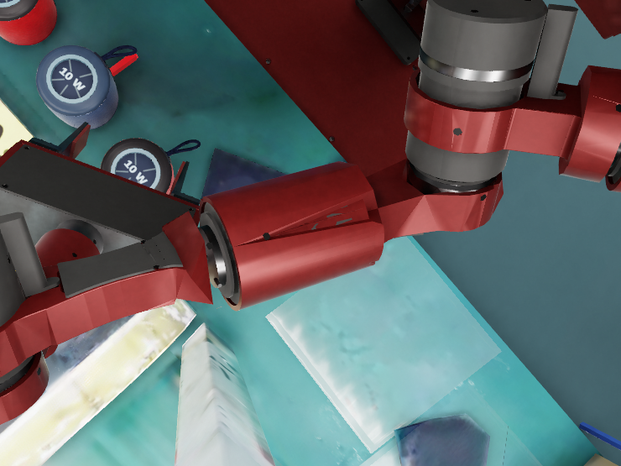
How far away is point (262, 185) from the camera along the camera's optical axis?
35.6cm

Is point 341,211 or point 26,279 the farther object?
point 341,211

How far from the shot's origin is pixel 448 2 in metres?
0.339

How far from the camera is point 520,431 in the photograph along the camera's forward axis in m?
0.805

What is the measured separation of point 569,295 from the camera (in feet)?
5.449

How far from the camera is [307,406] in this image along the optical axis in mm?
747

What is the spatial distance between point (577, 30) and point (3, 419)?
1751 millimetres

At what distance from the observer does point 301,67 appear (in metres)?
1.180

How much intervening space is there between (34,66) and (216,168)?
0.240 metres

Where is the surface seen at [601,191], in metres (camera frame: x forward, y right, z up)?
(1.683, 0.791, 0.112)

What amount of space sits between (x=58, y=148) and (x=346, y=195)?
27.7cm

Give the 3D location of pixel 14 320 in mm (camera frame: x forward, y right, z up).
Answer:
(293, -147, -43)

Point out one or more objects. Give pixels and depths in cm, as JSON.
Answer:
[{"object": "blue speaker", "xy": [76, 85], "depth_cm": 61.0}, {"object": "clear plastic bag", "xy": [396, 348], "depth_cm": 76.7}]

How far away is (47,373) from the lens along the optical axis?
13.20 inches

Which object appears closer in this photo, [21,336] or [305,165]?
[21,336]

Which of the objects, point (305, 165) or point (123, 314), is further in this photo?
point (305, 165)

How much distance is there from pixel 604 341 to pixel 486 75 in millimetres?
1563

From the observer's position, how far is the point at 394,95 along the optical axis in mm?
1219
